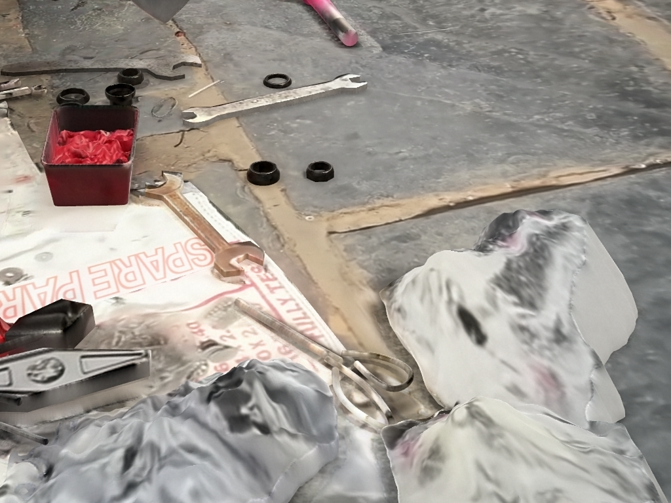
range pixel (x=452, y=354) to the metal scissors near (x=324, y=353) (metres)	0.12
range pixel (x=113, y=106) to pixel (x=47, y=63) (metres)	0.25
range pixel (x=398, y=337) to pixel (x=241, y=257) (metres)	0.22
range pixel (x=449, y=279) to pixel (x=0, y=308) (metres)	0.45
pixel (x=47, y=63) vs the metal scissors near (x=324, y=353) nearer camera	metal scissors near (x=324, y=353)
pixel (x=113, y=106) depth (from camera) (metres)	1.82
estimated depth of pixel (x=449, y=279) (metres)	1.50
